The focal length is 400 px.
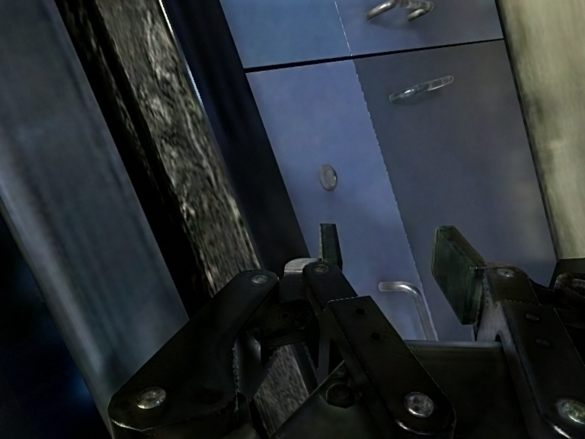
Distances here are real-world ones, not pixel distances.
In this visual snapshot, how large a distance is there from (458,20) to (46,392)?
0.661 m

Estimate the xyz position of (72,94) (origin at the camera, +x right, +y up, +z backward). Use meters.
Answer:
(-0.123, 0.070, -0.223)

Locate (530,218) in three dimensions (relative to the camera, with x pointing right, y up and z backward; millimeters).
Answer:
(445, 2, -744)

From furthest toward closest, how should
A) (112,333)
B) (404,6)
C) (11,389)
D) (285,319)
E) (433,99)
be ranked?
(433,99)
(404,6)
(112,333)
(11,389)
(285,319)

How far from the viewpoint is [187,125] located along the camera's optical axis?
226 mm

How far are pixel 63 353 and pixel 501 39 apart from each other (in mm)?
867

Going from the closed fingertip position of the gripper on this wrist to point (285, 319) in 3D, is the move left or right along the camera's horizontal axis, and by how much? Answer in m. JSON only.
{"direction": "left", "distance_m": 0.040}

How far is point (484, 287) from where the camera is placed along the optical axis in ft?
0.387

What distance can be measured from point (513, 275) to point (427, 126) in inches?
14.81

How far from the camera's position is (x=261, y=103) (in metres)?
0.268

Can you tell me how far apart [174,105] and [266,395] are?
0.199 meters

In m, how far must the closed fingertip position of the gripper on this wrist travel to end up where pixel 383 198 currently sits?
0.207

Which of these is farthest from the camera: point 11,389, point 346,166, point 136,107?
point 346,166

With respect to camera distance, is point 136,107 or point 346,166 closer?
point 136,107

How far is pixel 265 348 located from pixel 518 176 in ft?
2.436

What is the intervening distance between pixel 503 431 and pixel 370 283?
0.265 metres

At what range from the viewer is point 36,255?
0.201 metres

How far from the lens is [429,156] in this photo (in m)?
0.454

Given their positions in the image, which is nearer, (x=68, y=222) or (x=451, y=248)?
(x=451, y=248)

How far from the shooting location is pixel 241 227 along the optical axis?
0.228 meters

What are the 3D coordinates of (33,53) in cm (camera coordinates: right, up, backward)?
(-13.7, 8.8, -21.2)

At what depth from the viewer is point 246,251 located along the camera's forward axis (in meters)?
0.233

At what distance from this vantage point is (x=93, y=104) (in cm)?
23.1

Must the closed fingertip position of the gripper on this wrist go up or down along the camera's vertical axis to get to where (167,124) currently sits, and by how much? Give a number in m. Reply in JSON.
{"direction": "up", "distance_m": 0.067}

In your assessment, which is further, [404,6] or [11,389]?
[404,6]

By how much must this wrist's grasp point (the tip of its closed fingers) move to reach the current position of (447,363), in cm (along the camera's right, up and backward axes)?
(-0.4, -2.1, 8.1)

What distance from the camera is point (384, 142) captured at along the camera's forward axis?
0.382 metres
